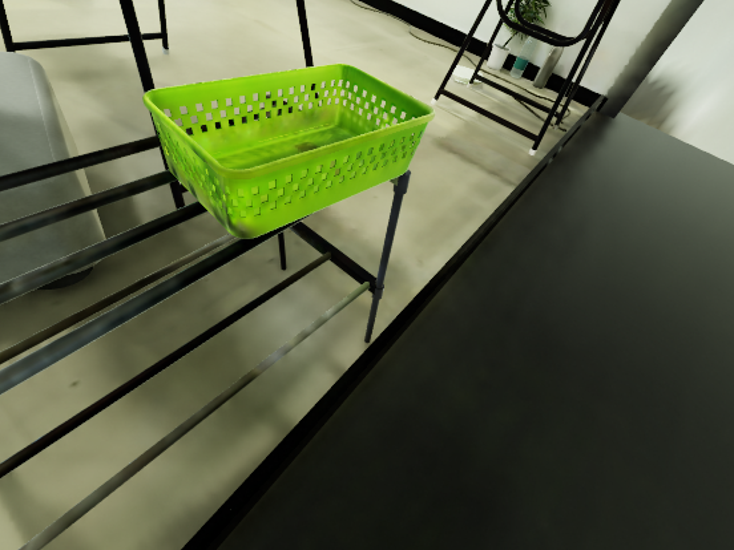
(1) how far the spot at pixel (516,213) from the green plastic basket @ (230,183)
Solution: 115.7 centimetres
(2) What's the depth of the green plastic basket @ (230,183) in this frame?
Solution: 27.5 centimetres
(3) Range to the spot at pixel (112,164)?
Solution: 94.1 centimetres
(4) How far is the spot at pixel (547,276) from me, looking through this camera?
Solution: 104.2 centimetres
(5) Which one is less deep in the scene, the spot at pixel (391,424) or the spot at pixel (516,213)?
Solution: The spot at pixel (391,424)
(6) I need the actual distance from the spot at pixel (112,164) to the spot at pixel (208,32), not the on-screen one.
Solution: 114.7 centimetres
